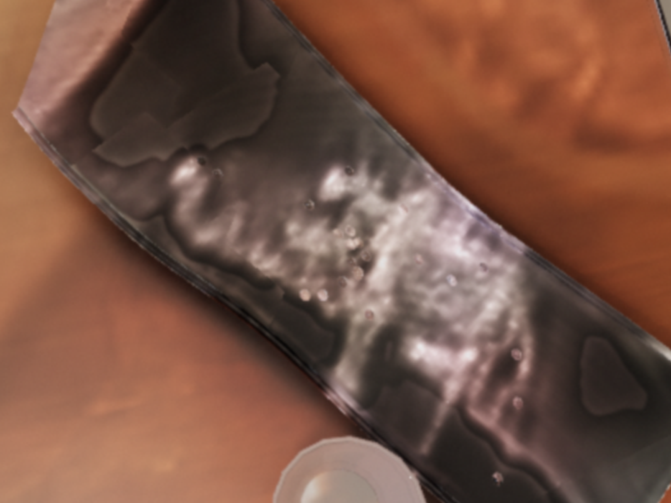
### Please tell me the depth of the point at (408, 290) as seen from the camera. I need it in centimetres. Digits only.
48.9

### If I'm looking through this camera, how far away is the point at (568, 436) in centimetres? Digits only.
46.9

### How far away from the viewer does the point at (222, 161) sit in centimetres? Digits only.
48.6

